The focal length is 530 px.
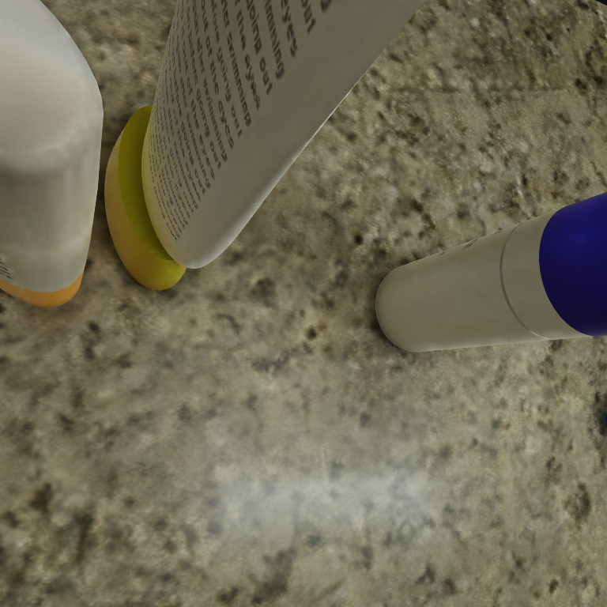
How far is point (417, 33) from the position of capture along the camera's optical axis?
245 millimetres

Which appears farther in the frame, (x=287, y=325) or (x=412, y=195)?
(x=412, y=195)

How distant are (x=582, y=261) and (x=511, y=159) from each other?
0.151m

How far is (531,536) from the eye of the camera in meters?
0.226

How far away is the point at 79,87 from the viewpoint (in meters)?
0.065

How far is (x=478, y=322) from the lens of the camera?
6.36 inches

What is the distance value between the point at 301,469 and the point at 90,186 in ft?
0.452

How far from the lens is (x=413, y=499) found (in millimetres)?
206

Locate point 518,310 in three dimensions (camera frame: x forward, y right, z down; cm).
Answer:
(14.5, 5.9, 0.2)

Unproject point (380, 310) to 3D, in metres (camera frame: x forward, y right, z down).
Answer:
(0.206, 0.030, 0.003)

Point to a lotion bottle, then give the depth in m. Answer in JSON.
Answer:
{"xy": [495, 301], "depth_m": 0.151}

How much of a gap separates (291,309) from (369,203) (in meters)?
0.058

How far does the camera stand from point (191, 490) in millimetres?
174

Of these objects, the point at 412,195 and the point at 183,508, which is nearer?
the point at 183,508

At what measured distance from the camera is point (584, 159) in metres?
0.278

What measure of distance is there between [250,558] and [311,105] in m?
0.160

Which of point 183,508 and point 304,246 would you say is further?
point 304,246

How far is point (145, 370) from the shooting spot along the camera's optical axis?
0.174 metres
